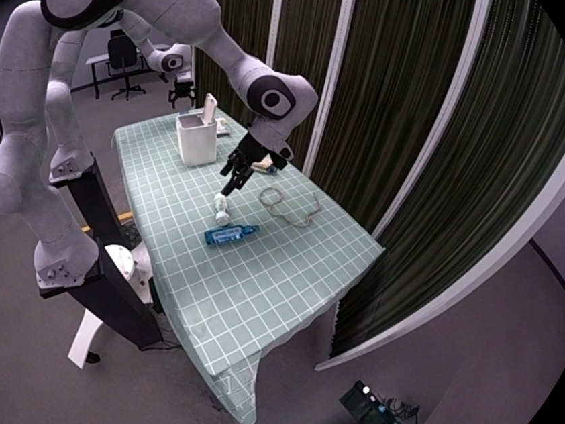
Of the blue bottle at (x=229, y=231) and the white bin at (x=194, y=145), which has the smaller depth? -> the blue bottle
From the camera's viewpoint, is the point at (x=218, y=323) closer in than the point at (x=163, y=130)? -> yes
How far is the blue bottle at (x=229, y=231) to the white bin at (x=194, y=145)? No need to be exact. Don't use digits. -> thirty-eight centimetres
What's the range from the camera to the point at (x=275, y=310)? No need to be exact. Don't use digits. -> fifty-four centimetres
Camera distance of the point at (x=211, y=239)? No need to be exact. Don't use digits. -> sixty centimetres
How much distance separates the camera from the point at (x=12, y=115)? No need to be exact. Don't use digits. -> seventeen centimetres
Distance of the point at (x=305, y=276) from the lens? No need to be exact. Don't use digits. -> sixty-two centimetres
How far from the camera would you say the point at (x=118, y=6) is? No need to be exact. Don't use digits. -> nineteen centimetres
